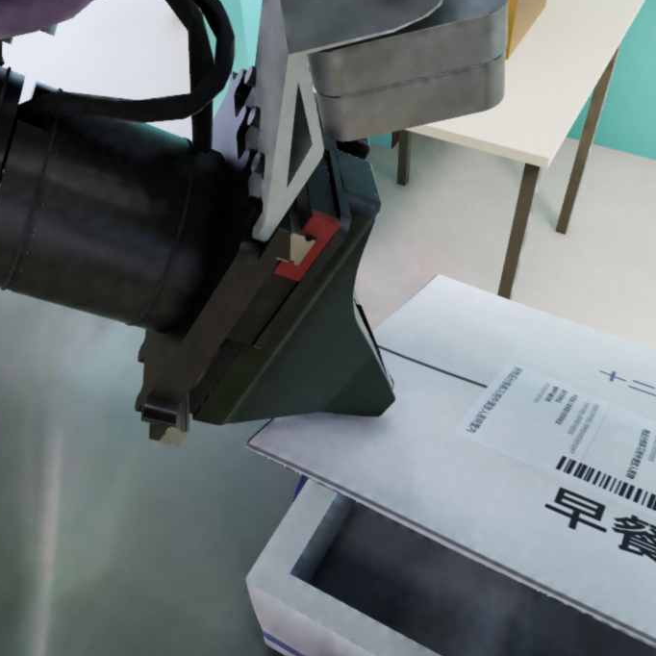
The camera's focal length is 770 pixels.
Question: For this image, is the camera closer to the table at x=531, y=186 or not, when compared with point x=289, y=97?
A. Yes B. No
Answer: B

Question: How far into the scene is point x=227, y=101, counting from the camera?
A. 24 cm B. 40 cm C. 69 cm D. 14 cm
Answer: A

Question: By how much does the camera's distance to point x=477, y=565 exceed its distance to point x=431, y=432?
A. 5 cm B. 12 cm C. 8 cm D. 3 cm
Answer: B

